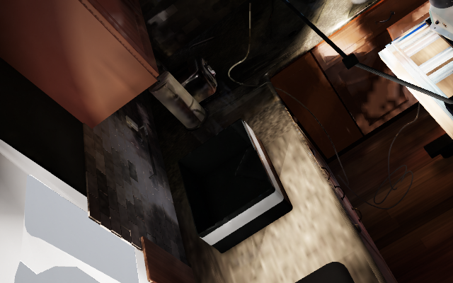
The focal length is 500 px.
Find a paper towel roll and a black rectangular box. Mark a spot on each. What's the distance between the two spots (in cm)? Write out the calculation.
Paper towel roll: pixel (192, 114), depth ~ 227.2 cm
Black rectangular box: pixel (245, 179), depth ~ 195.8 cm
Difference in the image plane ~ 35.6 cm
Depth difference = 227.2 - 195.8 = 31.4 cm
Straight-line distance = sqrt(difference in the image plane**2 + depth difference**2) = sqrt(35.6**2 + 31.4**2) = 47.5 cm
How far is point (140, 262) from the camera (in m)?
1.596
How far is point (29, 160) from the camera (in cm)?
139.2
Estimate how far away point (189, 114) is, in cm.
226.6
